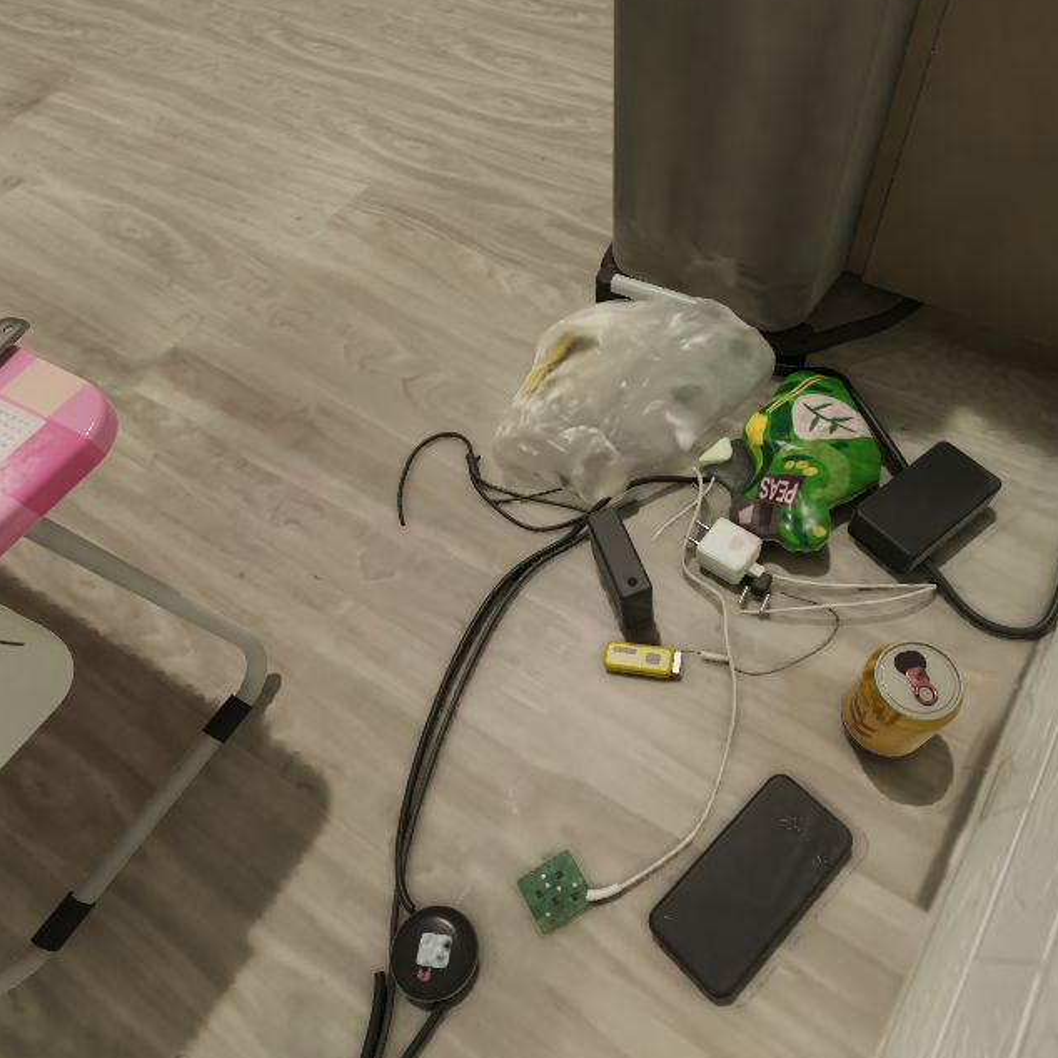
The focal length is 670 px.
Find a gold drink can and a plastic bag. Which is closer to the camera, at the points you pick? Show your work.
Gold drink can: at (913, 696), depth ≈ 44.6 cm
Plastic bag: at (609, 423), depth ≈ 61.1 cm
Comparison: 44.6 < 61.1
Closer: gold drink can
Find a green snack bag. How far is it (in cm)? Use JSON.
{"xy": [795, 439], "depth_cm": 61.3}
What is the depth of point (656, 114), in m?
0.578
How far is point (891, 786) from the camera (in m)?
0.505
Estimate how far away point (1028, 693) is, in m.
0.528
